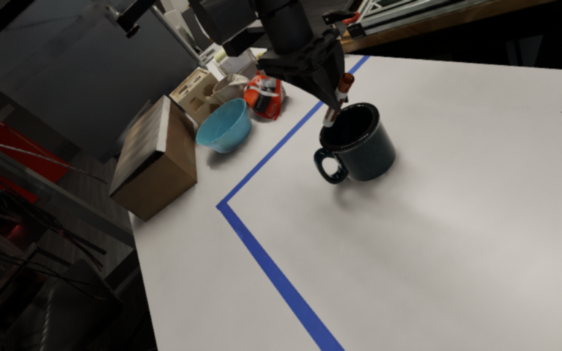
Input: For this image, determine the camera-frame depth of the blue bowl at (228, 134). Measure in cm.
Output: 85.7 cm.
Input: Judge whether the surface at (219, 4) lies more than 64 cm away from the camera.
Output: Nope.
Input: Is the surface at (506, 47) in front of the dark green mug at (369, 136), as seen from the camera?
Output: Nope.
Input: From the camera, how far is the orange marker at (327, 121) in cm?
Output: 51.8 cm.
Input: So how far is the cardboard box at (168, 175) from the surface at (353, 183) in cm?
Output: 52.3 cm.
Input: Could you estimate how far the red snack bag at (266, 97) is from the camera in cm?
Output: 89.0 cm.
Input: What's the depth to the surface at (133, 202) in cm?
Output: 90.1 cm.
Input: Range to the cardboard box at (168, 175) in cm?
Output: 88.1 cm.
